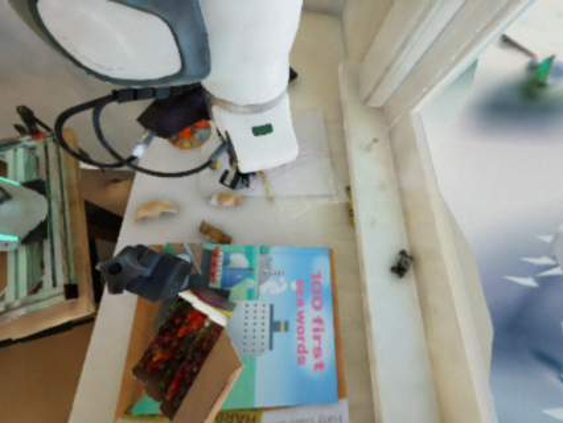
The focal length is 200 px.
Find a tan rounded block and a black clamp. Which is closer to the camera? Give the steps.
Tan rounded block: pixel (144, 208), depth ~ 35.0 cm
Black clamp: pixel (138, 278), depth ~ 21.6 cm
Comparison: 21.6 < 35.0
Closer to the camera: black clamp
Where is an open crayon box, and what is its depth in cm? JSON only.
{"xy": [217, 372], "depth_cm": 13.6}
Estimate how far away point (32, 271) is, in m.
0.509
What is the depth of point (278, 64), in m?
0.163
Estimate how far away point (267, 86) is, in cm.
17.3
